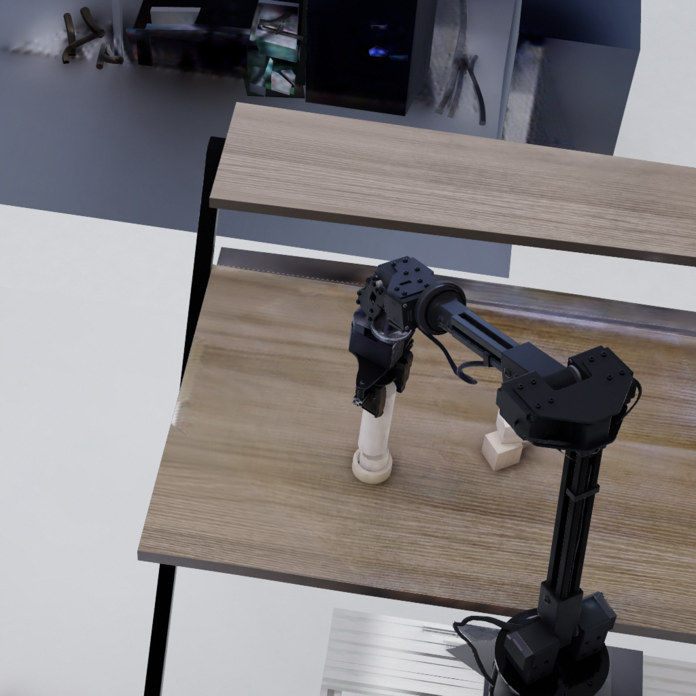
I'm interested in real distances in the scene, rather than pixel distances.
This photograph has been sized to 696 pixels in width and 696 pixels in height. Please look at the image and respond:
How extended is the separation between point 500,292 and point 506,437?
0.811 feet

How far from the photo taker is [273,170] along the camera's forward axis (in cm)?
181.6

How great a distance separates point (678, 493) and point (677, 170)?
1.257ft

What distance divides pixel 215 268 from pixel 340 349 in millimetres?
184

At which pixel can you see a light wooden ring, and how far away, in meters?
(380, 475), 1.695 meters

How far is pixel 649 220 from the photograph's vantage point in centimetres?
180.7

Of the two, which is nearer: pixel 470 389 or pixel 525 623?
pixel 525 623

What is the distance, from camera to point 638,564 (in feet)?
5.448

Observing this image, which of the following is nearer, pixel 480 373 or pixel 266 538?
pixel 266 538

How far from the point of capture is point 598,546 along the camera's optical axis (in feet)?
5.486

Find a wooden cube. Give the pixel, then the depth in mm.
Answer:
[506, 453], 1711 mm

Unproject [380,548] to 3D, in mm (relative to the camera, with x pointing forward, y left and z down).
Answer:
(1650, -32, 201)

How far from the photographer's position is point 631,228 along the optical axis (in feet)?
5.893

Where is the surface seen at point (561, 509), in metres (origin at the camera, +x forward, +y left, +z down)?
(1.339, -0.174, 0.131)

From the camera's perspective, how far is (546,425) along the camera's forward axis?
1.268 meters

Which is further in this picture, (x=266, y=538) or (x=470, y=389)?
(x=470, y=389)

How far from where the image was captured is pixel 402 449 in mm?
1737

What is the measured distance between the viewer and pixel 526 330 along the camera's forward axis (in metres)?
1.867

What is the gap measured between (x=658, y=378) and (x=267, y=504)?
0.472 meters
